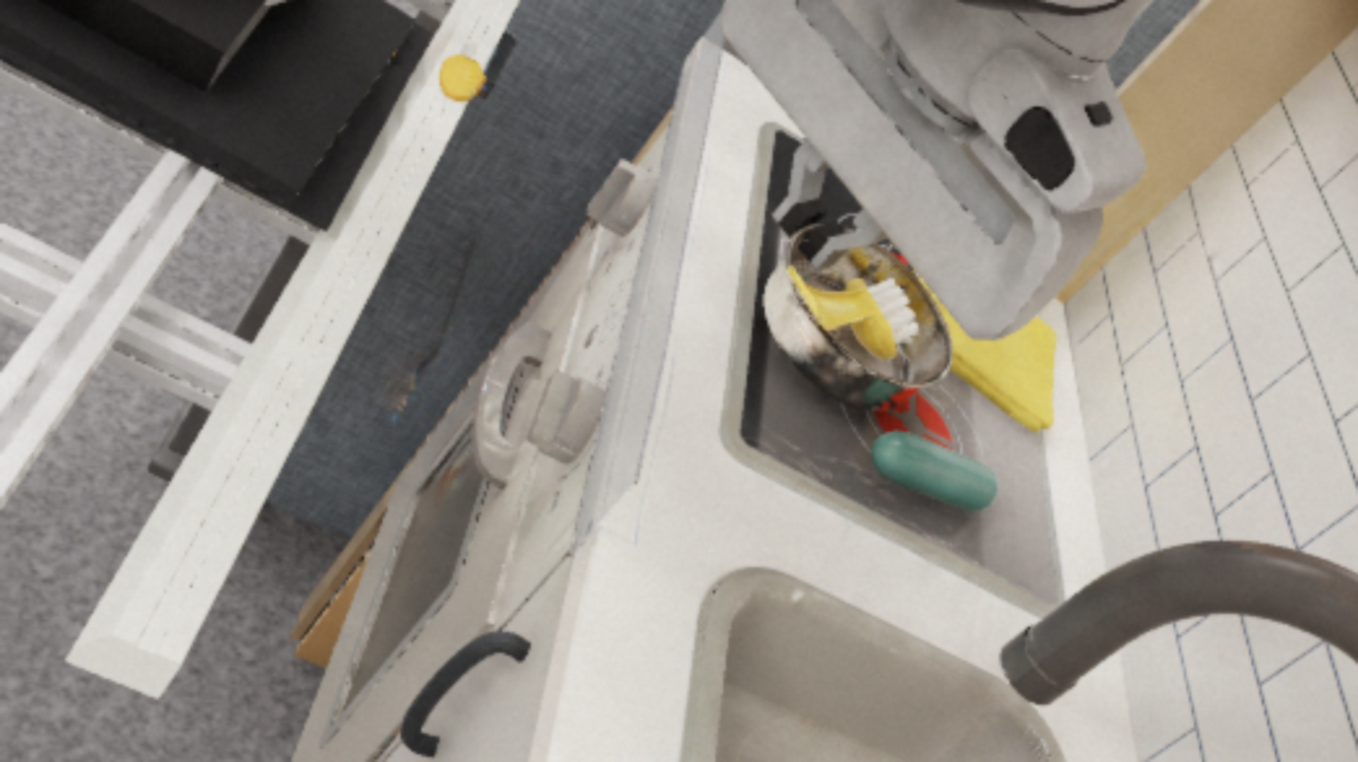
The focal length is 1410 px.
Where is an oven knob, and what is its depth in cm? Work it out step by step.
Pixel: (620, 193)
Opposite edges: (603, 226), (645, 169)
Apparent size = √((645 − 603)² + (226 − 169)²) = 71 px
Real size ≈ 3.9 cm
Distance from the camera = focal length × real size ÷ apparent size = 1410 × 3.9 ÷ 71 = 77.5 cm
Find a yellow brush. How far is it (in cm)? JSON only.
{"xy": [852, 305], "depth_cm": 64.9}
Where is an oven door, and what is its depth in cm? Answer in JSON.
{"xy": [409, 581], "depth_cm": 83.2}
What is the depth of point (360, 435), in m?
1.164
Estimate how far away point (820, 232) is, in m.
0.656
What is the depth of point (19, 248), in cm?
47.8
